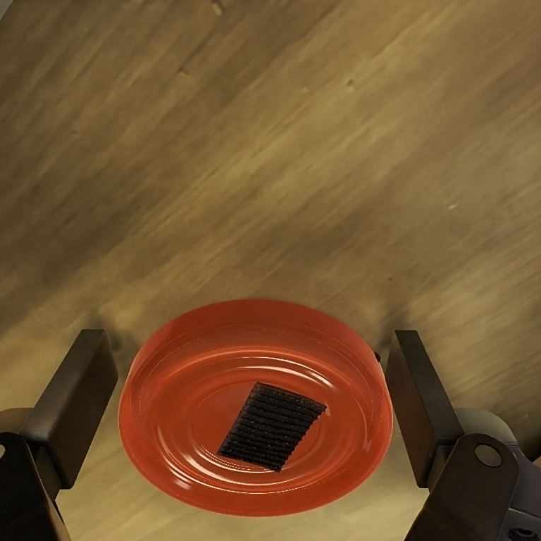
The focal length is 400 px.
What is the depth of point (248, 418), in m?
0.131
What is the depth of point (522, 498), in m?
0.078
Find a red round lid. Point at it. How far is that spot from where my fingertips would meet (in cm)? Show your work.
Where the fingertips would meet: at (252, 327), depth ~ 13.6 cm
Red round lid: at (239, 408), depth ~ 13.1 cm
Forward = object depth - fingertip depth = 13.1 - 13.6 = -0.5 cm
Right of the fingertips ~ -0.4 cm
Down from the fingertips ~ 2.6 cm
Straight-line distance = sqrt(forward**2 + right**2 + down**2) = sqrt((-0.5)**2 + (-0.4)**2 + 2.6**2) = 2.7 cm
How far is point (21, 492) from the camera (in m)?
0.074
